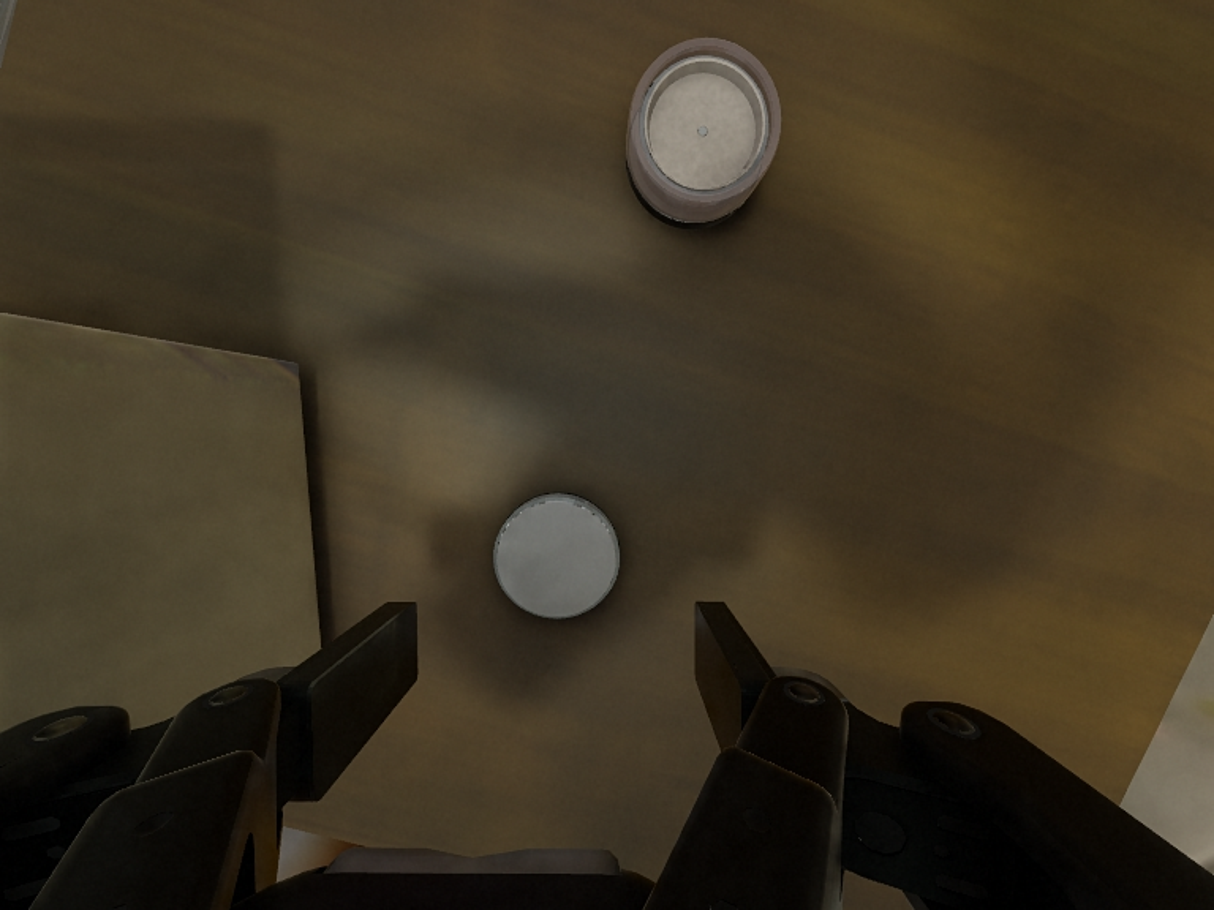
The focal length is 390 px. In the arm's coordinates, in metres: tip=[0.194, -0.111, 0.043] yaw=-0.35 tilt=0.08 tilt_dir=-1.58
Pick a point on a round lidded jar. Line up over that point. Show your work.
Round lidded jar: pixel (708, 136)
Where the gripper would land: (572, 552)
Error right in the image: about 0.055 m
Error up in the image: about 0.169 m
Image right, in the arm's axes = (cos(yaw), sin(yaw)) = (cos(-0.35), sin(-0.35)) = (0.939, -0.343)
Image up, in the arm's axes = (-sin(yaw), cos(yaw)) = (0.343, 0.939)
Move = error right * image right + error up * image up = 0.055 * (0.939, -0.343) + 0.169 * (0.343, 0.939) = (0.110, 0.140) m
New position = tip + move = (0.194, -0.111) + (0.110, 0.140) = (0.304, 0.029) m
Distance to move = sqrt(0.110^2 + 0.140^2) = 0.178 m
Lined up before the move (within 0.02 m)? 0.178 >= 0.02, so no
